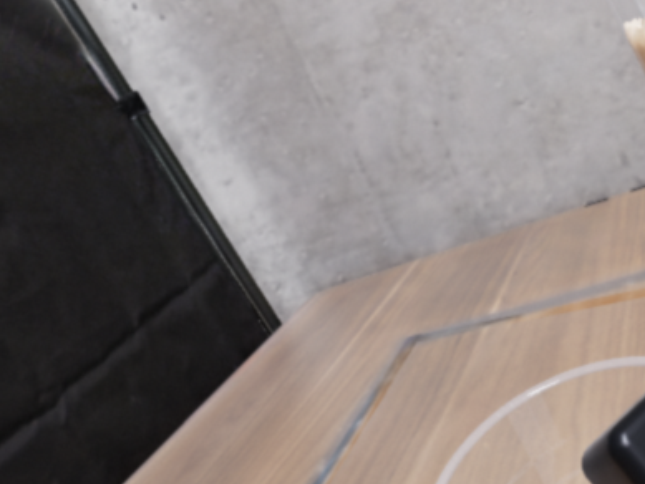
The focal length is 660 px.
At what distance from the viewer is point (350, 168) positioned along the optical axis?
867 millimetres

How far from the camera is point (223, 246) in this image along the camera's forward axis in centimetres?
92.9

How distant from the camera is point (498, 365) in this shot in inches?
20.19

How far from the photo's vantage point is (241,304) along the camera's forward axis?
0.939m

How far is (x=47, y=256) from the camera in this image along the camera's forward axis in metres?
0.755

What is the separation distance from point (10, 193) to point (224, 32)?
307 mm

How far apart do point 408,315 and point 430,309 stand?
0.026m

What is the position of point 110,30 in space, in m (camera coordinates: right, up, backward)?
(-0.272, 0.292, -0.962)

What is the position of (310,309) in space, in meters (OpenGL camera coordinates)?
(-0.003, -0.082, -0.913)

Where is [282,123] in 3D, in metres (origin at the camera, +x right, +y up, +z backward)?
(-0.043, 0.158, -0.890)

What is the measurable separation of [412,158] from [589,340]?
400 mm

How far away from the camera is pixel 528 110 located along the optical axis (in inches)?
28.36

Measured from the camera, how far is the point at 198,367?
0.852m

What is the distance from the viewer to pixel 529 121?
28.54 inches

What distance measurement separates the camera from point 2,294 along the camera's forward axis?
2.321ft
